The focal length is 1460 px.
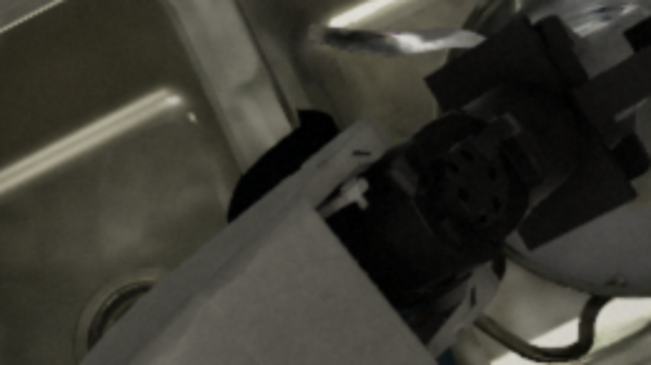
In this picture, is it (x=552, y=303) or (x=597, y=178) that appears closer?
(x=597, y=178)

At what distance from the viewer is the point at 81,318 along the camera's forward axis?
1116 millimetres

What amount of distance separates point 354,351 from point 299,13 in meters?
0.601

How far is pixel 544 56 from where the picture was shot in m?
0.694

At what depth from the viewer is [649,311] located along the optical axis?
1047 mm

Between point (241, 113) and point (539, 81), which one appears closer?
point (539, 81)

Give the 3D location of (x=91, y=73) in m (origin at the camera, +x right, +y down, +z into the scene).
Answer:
(-0.176, -0.082, 1.088)

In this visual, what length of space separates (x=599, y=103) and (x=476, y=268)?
0.366 ft

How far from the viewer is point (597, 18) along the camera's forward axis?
111.7cm

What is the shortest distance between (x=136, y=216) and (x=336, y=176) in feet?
1.841

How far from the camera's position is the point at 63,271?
3.696 ft

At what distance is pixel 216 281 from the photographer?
1.771 ft

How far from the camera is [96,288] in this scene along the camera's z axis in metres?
1.121

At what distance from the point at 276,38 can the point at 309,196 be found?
20.85 inches

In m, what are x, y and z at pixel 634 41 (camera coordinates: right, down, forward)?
(0.141, -0.064, 0.663)

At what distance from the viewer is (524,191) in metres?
0.647

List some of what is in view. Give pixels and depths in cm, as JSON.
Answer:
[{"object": "metal utensil", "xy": [366, 41], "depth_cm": 78.7}]
